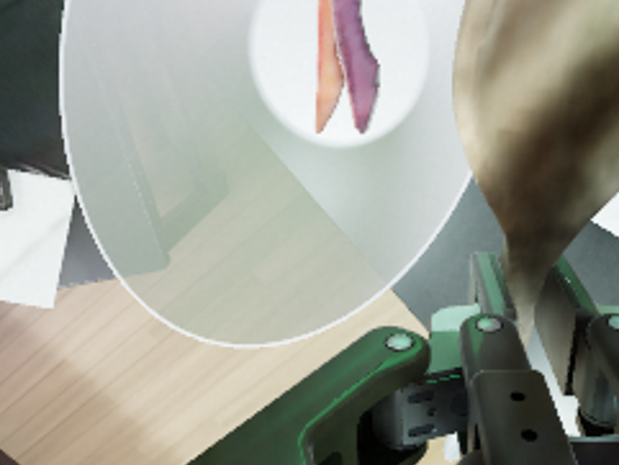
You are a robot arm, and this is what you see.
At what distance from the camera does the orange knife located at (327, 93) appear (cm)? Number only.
56.8
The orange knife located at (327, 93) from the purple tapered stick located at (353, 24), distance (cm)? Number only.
7.3
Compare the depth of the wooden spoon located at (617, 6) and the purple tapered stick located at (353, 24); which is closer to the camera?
wooden spoon
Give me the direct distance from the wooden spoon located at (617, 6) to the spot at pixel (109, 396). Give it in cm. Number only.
169.1
